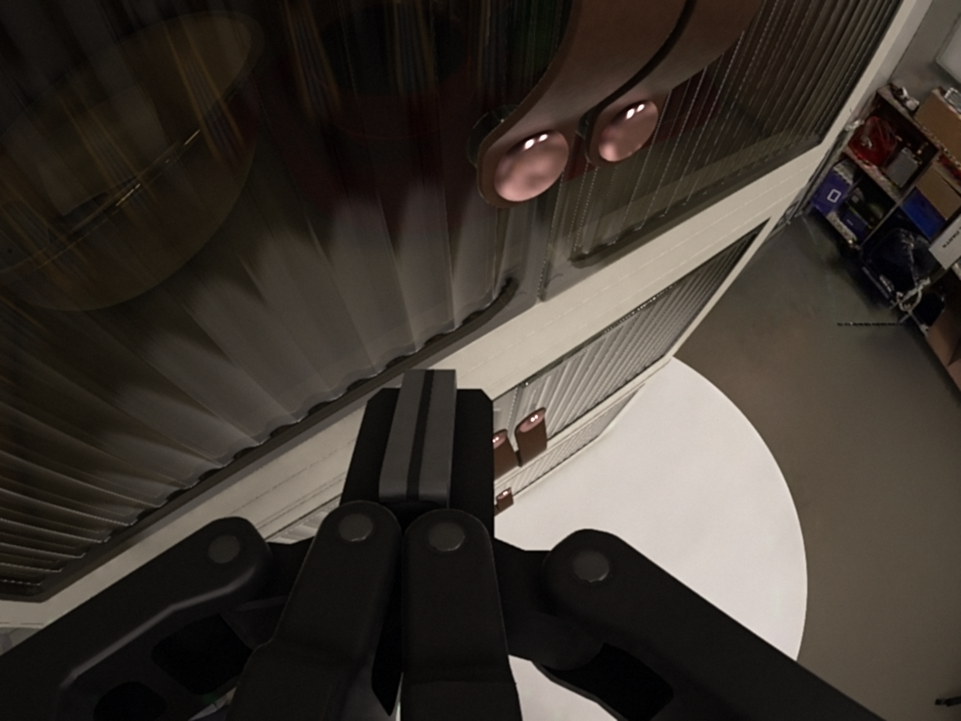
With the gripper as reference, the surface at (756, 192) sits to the right.
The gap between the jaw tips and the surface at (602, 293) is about 9.1 centimetres.
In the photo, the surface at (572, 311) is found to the right of the gripper.
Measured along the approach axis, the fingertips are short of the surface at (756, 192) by 11.6 centimetres.
